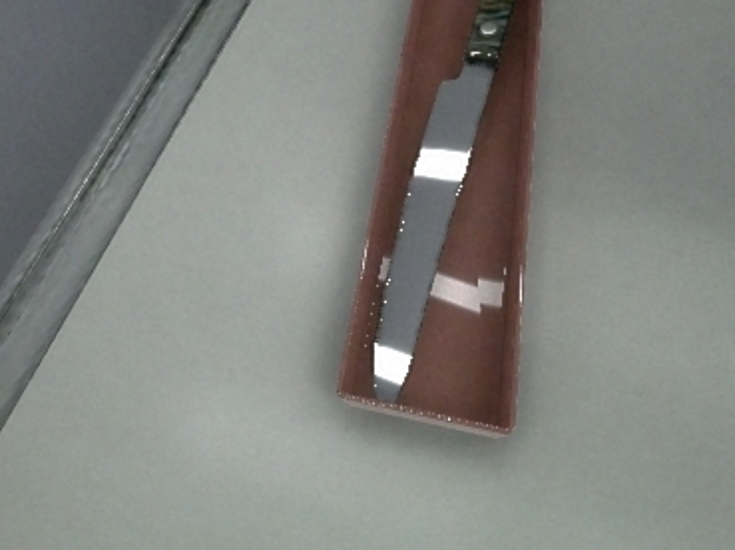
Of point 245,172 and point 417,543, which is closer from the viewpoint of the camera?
point 417,543

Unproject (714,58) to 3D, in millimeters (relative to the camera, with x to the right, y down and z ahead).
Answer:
(122, -79, 198)

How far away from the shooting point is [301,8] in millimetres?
228

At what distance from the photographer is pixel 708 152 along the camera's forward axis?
18.7 centimetres

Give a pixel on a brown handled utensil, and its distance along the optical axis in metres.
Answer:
(445,128), 0.182 metres

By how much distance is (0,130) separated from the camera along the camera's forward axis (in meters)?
0.22

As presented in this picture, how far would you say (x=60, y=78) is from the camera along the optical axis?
239 millimetres

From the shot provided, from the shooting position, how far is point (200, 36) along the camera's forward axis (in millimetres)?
245

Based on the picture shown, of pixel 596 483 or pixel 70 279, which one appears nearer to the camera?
pixel 596 483

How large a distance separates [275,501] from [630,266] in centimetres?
13.1

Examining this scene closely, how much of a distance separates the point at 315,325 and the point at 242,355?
0.03 m

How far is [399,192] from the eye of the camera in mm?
189

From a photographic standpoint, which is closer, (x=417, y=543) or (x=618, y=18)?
(x=417, y=543)

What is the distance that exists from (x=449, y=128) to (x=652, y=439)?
4.30 inches

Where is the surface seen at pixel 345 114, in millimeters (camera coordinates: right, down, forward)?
(-10, -66, 206)

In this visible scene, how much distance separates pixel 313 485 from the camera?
16.3 cm

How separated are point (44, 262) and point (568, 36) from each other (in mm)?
241

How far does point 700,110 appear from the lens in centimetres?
19.2
